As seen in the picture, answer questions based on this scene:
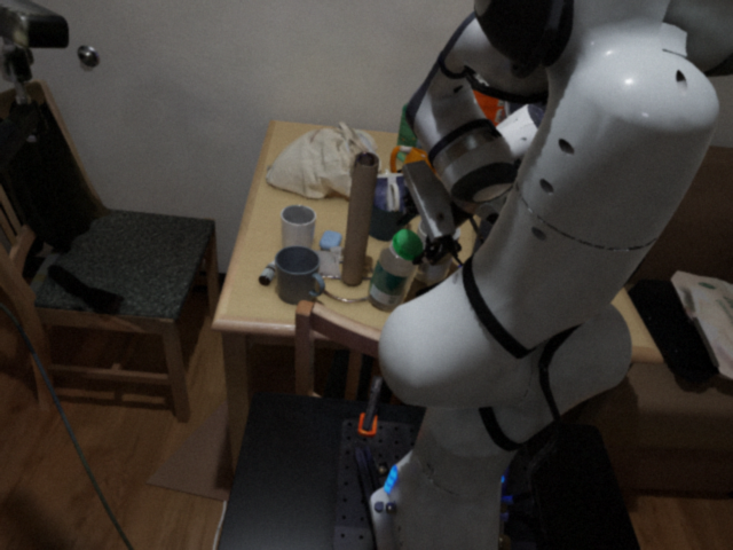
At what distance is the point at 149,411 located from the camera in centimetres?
175.8

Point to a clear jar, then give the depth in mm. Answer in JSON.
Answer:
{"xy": [391, 285], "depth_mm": 1059}

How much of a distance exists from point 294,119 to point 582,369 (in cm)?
142.1

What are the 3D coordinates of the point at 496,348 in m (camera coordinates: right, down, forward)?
(0.108, 0.061, 0.456)

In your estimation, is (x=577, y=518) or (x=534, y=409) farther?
(x=577, y=518)

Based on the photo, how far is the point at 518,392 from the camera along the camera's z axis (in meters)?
0.506

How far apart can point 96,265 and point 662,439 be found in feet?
5.397

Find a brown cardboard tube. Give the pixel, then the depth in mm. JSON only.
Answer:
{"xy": [361, 177], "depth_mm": 991}

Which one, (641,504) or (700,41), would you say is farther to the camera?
(641,504)

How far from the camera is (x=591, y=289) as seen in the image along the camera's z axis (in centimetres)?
40.1

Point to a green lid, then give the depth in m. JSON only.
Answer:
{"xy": [408, 250], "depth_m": 1.010}

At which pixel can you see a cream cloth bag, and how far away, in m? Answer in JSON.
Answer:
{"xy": [332, 151], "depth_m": 1.359}

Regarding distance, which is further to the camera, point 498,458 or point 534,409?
point 498,458

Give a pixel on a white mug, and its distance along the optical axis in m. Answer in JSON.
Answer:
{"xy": [299, 218], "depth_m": 1.239}

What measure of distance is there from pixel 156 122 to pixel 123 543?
4.031ft

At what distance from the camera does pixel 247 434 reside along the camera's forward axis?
2.825ft

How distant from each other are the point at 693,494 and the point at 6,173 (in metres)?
2.227

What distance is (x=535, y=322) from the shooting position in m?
0.432

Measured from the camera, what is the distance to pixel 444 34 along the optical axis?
1568 mm

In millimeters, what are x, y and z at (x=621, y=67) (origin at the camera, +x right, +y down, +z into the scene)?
(152, -124, 328)

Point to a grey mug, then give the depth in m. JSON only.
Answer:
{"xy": [292, 288], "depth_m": 1.063}

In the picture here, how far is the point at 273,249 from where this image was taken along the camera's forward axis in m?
1.225

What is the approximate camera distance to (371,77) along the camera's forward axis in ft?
5.405
